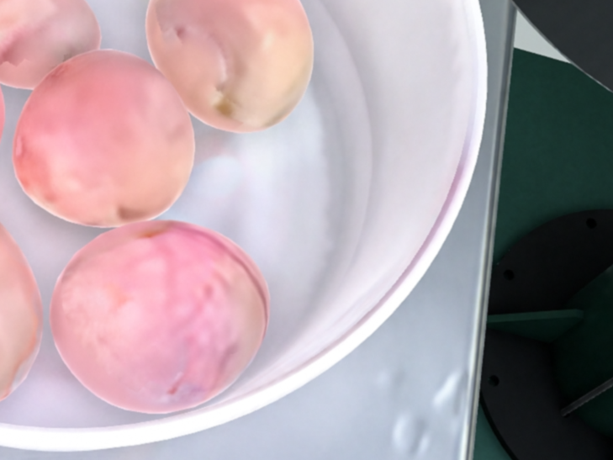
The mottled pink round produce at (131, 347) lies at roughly 31.6 cm from the camera.
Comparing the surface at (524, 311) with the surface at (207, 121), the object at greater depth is the surface at (524, 311).
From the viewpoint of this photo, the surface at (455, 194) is 30.5 cm away.
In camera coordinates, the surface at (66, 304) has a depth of 32.1 cm.
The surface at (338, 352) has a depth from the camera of 28.7 cm.
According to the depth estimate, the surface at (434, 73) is 33.7 cm from the camera.
